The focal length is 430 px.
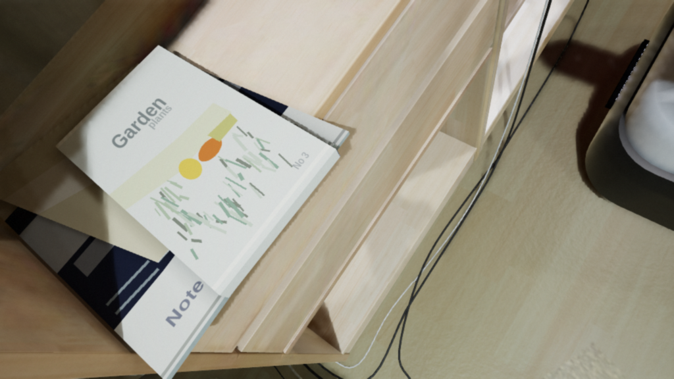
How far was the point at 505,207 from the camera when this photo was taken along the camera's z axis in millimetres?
1059

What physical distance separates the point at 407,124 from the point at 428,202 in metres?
0.505

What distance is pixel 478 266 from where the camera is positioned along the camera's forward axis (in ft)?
3.360

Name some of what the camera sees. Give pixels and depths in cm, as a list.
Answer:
- garden book (224,146): 32.6 cm
- black cable (538,39): 77.4 cm
- booklet (155,294): 31.3 cm

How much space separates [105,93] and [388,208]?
0.739 meters

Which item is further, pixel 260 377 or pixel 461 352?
pixel 260 377

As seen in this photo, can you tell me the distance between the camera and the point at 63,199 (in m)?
0.362

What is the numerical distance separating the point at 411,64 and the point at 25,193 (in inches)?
15.25

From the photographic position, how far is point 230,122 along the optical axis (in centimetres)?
33.3

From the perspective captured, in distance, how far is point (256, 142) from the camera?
0.321 meters

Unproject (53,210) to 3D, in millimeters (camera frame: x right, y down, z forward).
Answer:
(-239, 17, 360)

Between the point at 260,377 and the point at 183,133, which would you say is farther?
the point at 260,377

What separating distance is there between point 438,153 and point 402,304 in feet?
1.245

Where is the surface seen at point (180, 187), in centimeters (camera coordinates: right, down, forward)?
(-11.8, -0.1, 32.2)

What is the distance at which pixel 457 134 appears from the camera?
3.408 feet

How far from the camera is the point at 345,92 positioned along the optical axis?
0.373 meters

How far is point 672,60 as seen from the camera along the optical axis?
76.3 centimetres

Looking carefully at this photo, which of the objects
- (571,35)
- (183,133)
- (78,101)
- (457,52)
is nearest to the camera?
(183,133)
